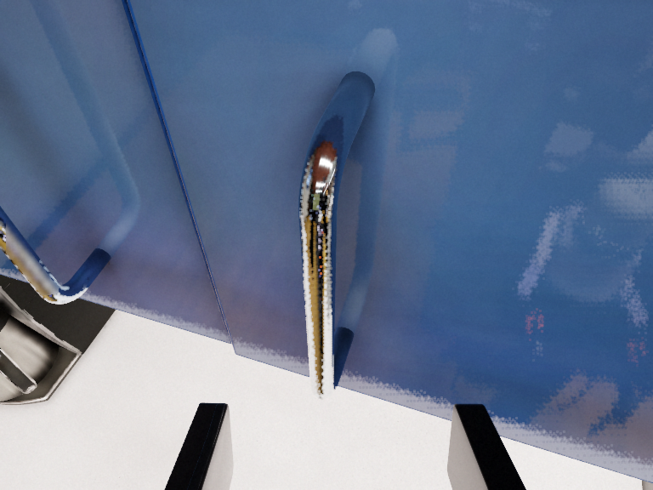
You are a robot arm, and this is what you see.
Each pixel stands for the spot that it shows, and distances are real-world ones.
The direct distance between the point at (x=170, y=323) and the point at (x=200, y=470) works out to 14.9 centimetres.
The photo places the point at (x=255, y=452) at a depth of 73.9 centimetres.
The camera is separated from the point at (x=200, y=470) by 9.3 centimetres.
